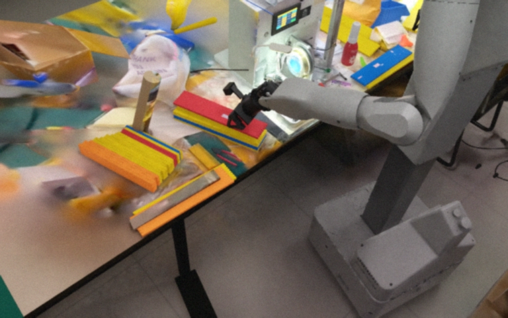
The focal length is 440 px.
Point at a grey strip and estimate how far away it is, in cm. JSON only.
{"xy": [150, 214], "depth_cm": 132.9}
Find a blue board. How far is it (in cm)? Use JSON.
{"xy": [380, 65], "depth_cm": 184.5}
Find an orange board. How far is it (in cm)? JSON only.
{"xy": [130, 162], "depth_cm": 141.9}
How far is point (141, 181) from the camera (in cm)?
139.4
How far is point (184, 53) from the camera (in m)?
1.738
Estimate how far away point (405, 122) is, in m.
1.044
